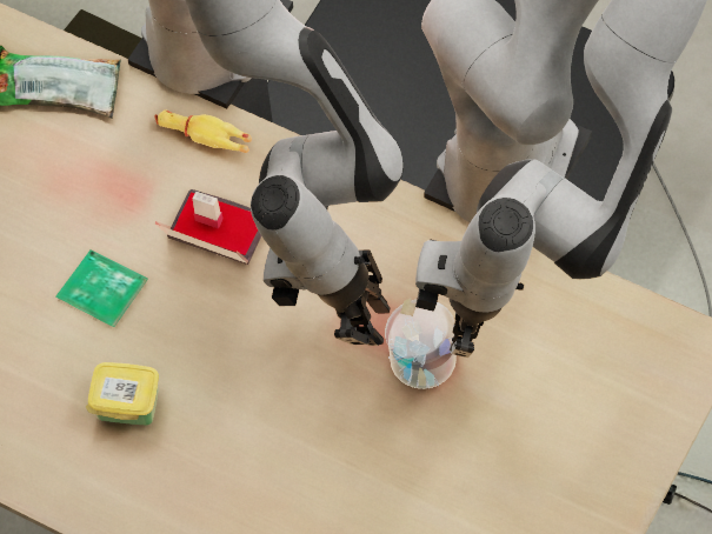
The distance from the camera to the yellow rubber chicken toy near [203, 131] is 3.77 meters.
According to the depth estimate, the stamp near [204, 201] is 3.67 meters from the camera.
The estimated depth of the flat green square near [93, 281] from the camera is 3.69 meters.
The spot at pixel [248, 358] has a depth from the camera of 3.63 meters.
